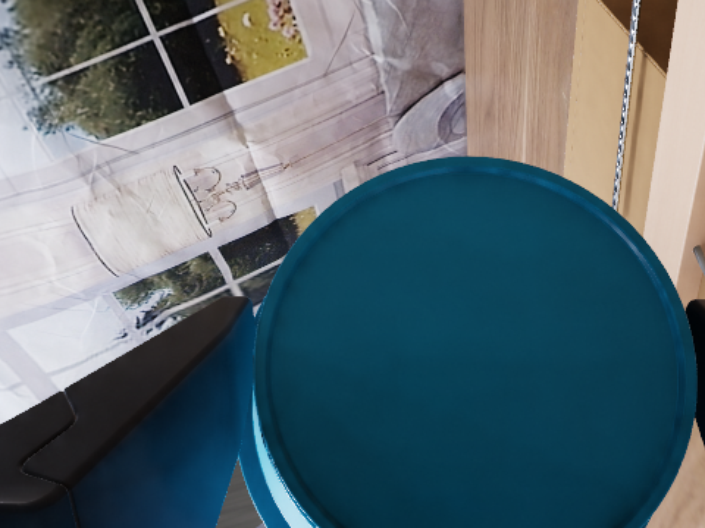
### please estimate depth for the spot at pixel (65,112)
approx. 692 mm

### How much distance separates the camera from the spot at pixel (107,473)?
approx. 68 mm

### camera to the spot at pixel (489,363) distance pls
approx. 95 mm

